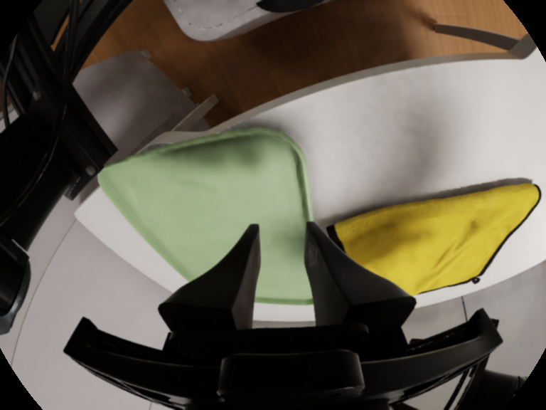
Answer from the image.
From the camera's viewpoint, is pixel (446, 371) closer in than the yellow towel seen at (421, 256)? Yes or no?
yes

How far away does pixel (167, 28) sit from the point where this was shot in cm? Just the number.
60.8

Distance from camera: which is greater, pixel (394, 268) or pixel (153, 340)?
pixel (153, 340)

How far is pixel (409, 100) away from the yellow towel seen at (421, 256) in cm? Just the number.
21.4

which is deeper pixel (141, 9) or pixel (409, 100)
pixel (141, 9)

Distance of pixel (162, 248) from the lens in cm? Just the number.
32.9

Length of the straight line joining pixel (394, 268) and pixel (446, 371) in cm? Just the number.
26.9

